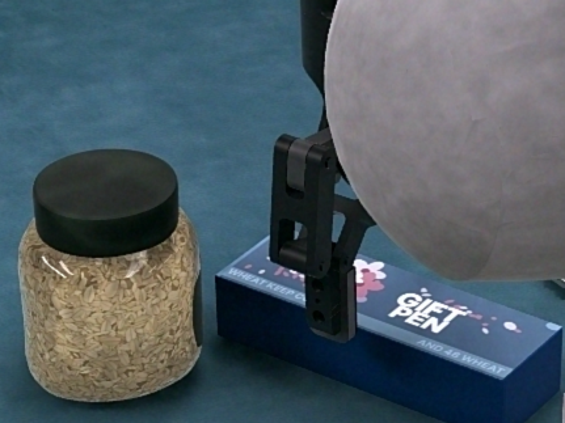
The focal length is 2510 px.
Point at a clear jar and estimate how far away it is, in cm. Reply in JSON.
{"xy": [157, 337], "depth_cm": 113.0}
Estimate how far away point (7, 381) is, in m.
1.17
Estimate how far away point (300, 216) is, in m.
1.06
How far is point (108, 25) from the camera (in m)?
1.49
